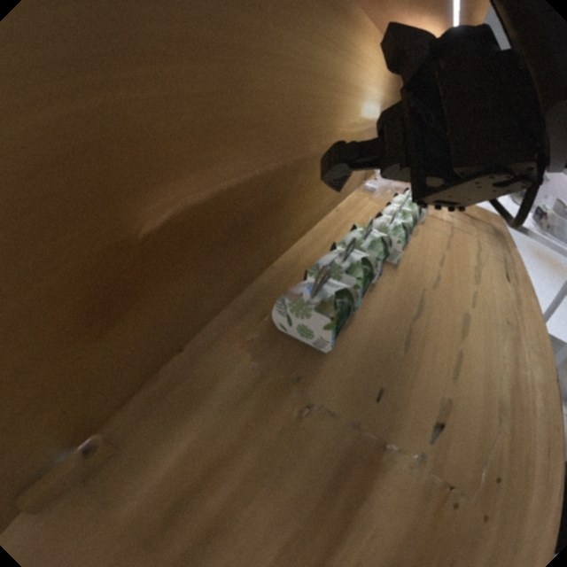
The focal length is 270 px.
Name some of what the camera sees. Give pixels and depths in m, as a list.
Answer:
- leaf print gift box (318, 315): 0.247 m

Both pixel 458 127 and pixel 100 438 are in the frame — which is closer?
pixel 458 127

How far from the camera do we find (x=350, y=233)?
35.2cm

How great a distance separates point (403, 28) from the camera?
0.437ft

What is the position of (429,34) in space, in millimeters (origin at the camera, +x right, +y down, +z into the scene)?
(127, -217, 133)

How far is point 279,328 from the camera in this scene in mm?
289

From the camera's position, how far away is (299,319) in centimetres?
25.8

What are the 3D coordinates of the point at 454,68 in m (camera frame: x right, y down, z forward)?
(0.087, -0.109, 0.083)

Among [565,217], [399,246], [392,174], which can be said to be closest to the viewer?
[392,174]

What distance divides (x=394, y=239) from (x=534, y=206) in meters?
1.141

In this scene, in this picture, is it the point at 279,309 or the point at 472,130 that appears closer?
the point at 472,130

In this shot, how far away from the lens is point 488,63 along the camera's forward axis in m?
0.068

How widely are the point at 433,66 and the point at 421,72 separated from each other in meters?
0.012

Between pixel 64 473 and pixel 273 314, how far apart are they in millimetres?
259

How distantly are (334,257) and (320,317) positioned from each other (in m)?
0.089

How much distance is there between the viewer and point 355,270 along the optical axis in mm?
292

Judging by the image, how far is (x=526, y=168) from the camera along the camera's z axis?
75 millimetres

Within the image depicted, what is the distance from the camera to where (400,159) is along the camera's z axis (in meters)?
0.171
